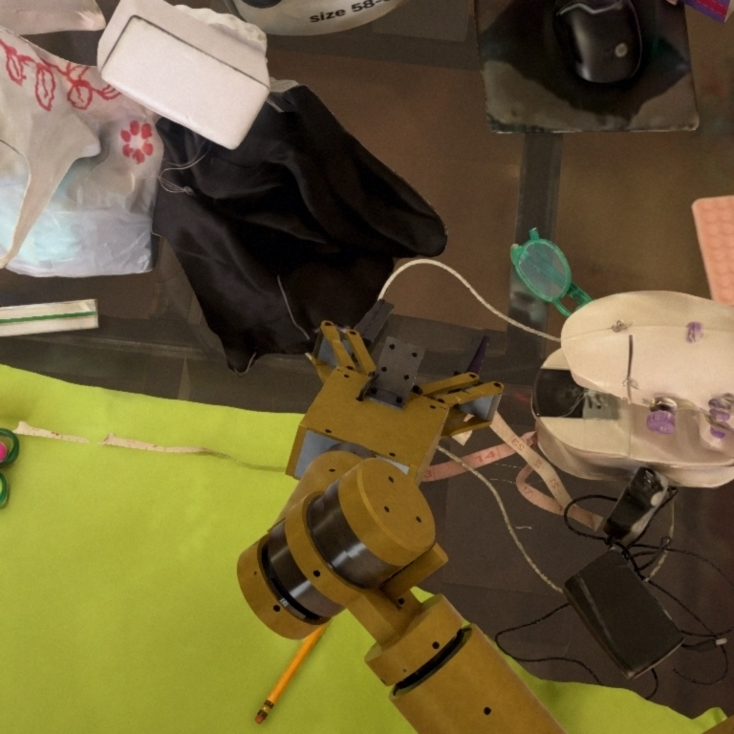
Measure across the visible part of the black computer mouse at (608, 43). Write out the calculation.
Real size ≈ 7.1 cm
Endpoints: (557, 43), (641, 43)
Apparent size = 641 − 557 = 84 px
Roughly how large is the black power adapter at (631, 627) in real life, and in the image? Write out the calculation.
Real size ≈ 8.9 cm
Endpoints: (585, 565), (658, 663)
Apparent size = √((658 − 585)² + (663 − 565)²) = 122 px
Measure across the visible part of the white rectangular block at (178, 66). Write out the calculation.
Real size ≈ 13.6 cm
Endpoints: (106, 27), (259, 110)
Apparent size = √((259 − 106)² + (110 − 27)²) = 174 px
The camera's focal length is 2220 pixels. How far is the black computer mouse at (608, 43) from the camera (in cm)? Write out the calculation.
Depth = focal length × real size ÷ apparent size = 2220 × 7.1 ÷ 84 = 187.6 cm
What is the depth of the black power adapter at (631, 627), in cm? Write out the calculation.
Depth = focal length × real size ÷ apparent size = 2220 × 8.9 ÷ 122 = 162.0 cm
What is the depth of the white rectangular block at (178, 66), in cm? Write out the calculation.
Depth = focal length × real size ÷ apparent size = 2220 × 13.6 ÷ 174 = 173.5 cm
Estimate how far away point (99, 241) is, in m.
1.744
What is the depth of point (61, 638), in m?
1.666
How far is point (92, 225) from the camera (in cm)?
172.7
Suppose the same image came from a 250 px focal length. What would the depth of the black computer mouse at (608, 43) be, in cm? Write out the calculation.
Depth = focal length × real size ÷ apparent size = 250 × 7.1 ÷ 84 = 21.1 cm
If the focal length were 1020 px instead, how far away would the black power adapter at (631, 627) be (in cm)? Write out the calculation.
Depth = focal length × real size ÷ apparent size = 1020 × 8.9 ÷ 122 = 74.4 cm
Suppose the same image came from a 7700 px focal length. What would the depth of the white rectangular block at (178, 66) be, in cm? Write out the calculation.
Depth = focal length × real size ÷ apparent size = 7700 × 13.6 ÷ 174 = 601.8 cm
